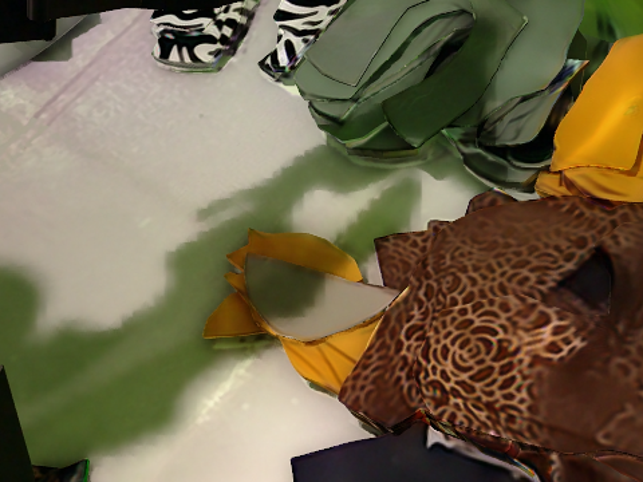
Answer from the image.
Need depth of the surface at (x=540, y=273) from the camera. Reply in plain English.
Approximately 447 millimetres.
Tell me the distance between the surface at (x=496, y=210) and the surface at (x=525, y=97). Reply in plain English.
87 millimetres
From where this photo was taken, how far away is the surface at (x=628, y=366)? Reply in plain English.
About 406 millimetres from the camera.
